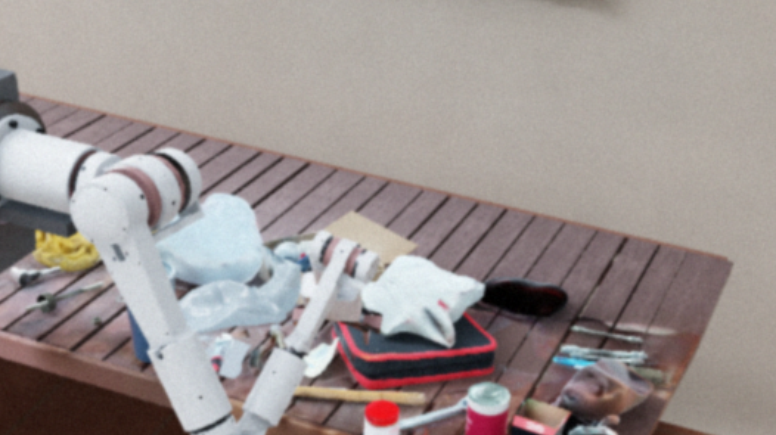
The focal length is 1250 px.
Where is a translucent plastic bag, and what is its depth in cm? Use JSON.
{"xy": [204, 301], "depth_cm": 232.6}
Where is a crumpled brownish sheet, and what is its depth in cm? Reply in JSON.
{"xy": [590, 391], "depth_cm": 206.3}
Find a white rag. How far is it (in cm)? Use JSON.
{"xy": [413, 297], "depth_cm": 220.4}
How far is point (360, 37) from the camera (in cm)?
319.2
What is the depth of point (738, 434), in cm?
334.0
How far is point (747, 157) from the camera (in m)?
2.981
